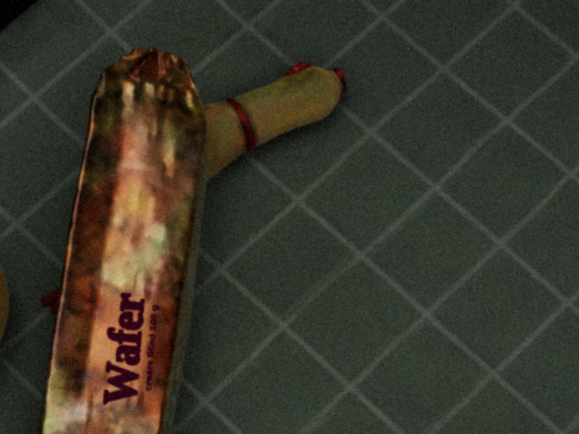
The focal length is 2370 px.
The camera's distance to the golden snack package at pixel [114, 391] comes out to 924 mm.
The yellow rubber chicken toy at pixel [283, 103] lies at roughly 1014 mm from the camera.
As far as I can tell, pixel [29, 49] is 1040 mm from the camera.
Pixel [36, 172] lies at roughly 1018 mm from the camera.
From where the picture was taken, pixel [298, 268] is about 1004 mm away.
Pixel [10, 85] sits 1032 mm from the camera.
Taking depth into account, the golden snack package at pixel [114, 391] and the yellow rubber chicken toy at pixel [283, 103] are 162 mm apart.
